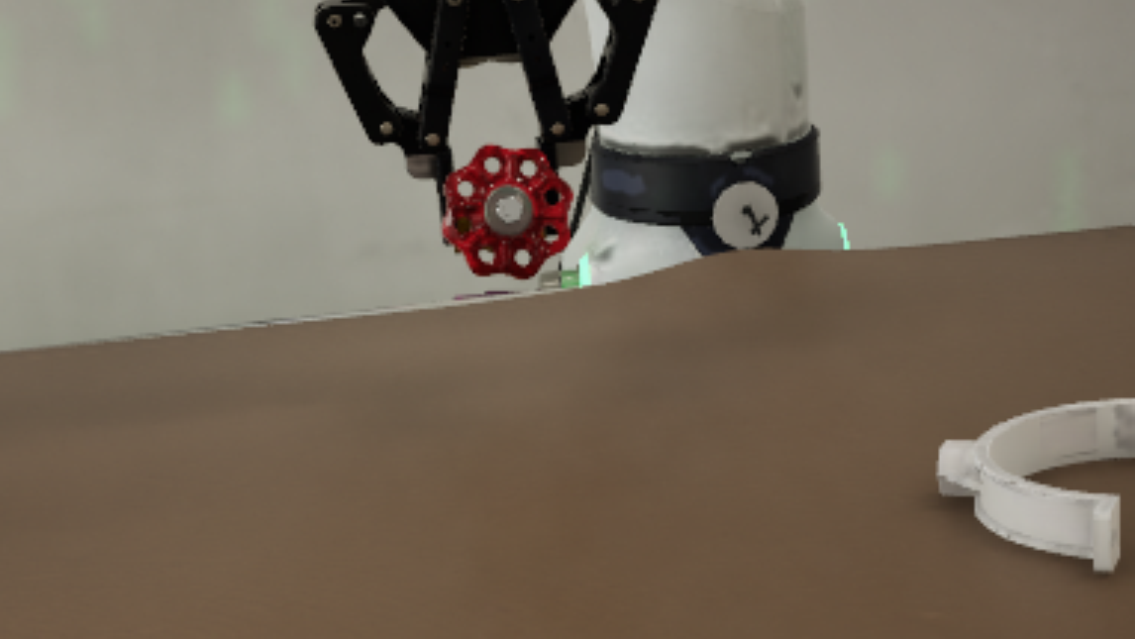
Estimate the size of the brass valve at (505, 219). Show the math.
Physical size ~ 4.8 cm
Opposite edges: (502, 273), (511, 148)
Size in pixels = sqrt((511 - 502)**2 + (273 - 148)**2) = 125 px
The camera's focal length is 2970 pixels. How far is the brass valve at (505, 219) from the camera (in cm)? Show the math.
Distance from the camera = focal length * physical size / size in pixels = 2970 * 4.8 / 125 = 114.0 cm
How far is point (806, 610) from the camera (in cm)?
95.1
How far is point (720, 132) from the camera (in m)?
1.503
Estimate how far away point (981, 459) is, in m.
1.013
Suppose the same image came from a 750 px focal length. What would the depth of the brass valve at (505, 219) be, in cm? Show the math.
Distance from the camera = focal length * physical size / size in pixels = 750 * 4.8 / 125 = 28.8 cm
